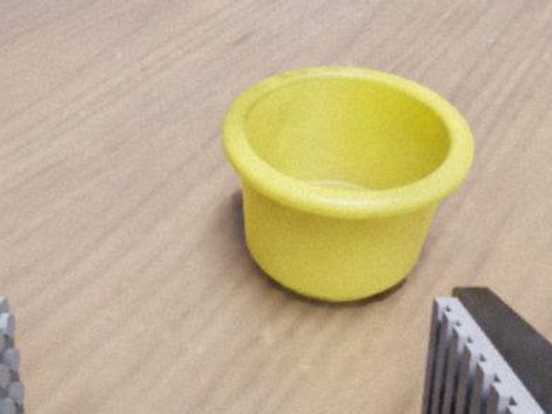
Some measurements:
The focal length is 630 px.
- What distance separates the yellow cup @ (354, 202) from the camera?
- 4.7 in or so.
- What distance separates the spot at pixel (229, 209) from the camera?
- 6.8 in or so.
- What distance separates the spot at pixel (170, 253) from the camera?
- 6.3 in or so.
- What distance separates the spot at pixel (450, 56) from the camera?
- 9.7 in or so.
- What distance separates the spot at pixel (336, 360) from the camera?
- 5.4 in or so.
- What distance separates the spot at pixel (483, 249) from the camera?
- 6.5 in or so.
